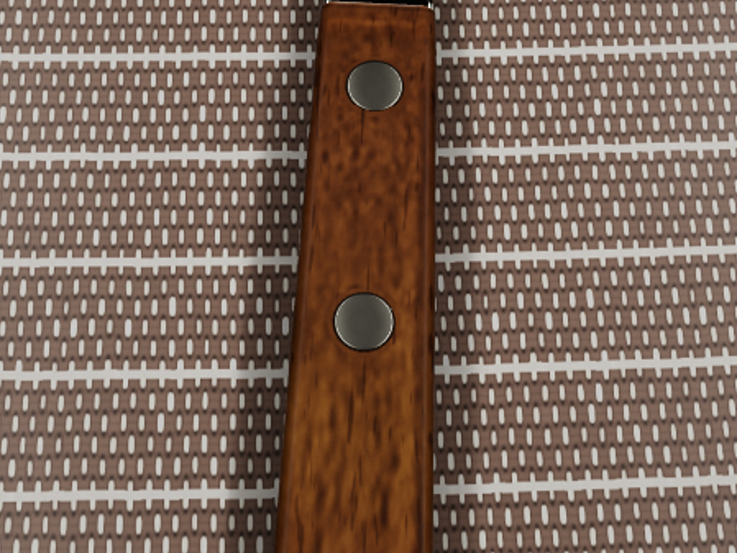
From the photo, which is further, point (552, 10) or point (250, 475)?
point (552, 10)

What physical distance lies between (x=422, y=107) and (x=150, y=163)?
3.3cm

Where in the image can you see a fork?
[360, 169]

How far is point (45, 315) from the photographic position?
5.39 inches

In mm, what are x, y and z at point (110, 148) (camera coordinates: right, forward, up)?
(-29, 144, 15)

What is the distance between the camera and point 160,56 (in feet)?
0.49

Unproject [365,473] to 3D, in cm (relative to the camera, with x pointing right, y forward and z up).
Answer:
(0.0, 12.0, -1.9)

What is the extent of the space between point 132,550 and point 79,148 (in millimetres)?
46

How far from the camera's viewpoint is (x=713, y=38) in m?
0.15

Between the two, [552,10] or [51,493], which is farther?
[552,10]

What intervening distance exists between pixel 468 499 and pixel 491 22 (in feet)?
0.19

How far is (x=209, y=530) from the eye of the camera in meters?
0.13

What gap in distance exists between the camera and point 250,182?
0.14 meters

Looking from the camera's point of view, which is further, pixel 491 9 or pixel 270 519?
pixel 491 9

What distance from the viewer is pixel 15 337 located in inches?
5.35

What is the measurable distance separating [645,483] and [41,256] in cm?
7.0

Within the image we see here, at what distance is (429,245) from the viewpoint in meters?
0.13

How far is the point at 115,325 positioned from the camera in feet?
0.45
